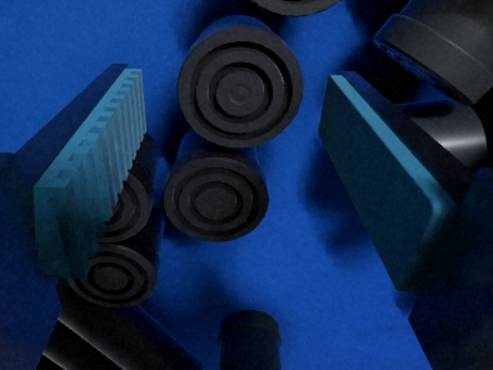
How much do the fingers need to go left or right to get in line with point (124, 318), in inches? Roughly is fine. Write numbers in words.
Two inches left.
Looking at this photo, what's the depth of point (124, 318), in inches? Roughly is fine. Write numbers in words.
Six inches.
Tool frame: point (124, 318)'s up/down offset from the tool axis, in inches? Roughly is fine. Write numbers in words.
Four inches down.
